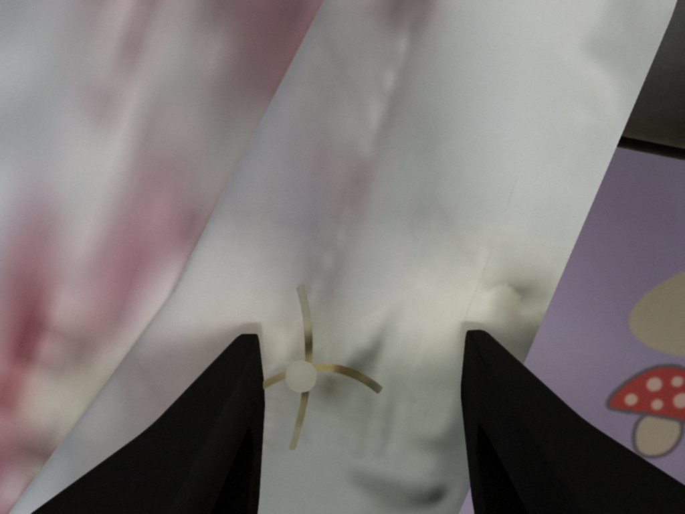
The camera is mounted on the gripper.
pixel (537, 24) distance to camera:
4.1 inches
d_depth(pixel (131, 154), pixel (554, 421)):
1.1 inches
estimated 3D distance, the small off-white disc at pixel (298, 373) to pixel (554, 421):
1.7 inches
